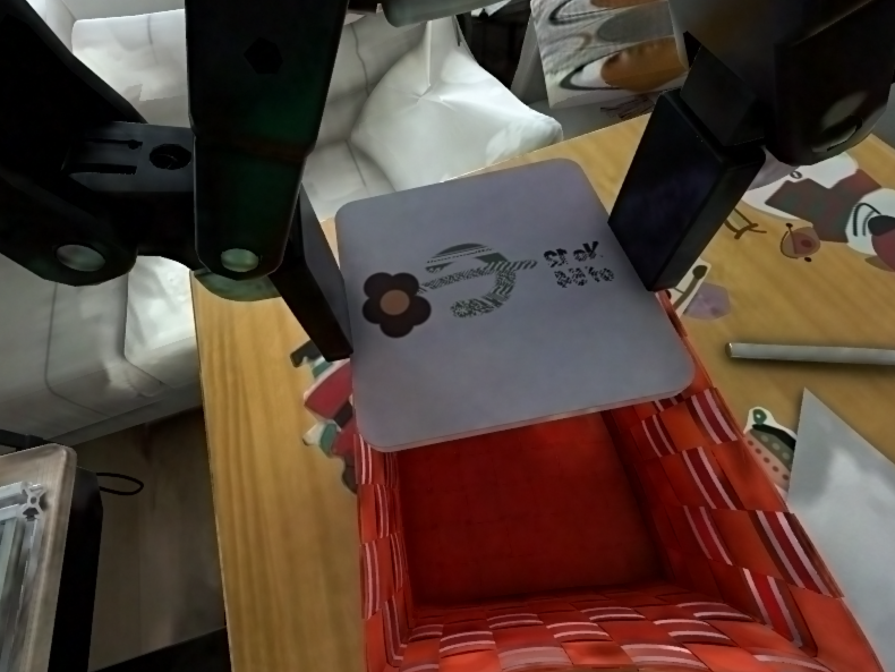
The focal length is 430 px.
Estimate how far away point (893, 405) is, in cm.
22.2
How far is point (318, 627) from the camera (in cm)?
20.0
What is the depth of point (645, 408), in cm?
19.0
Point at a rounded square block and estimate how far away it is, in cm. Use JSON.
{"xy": [530, 241], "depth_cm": 10.6}
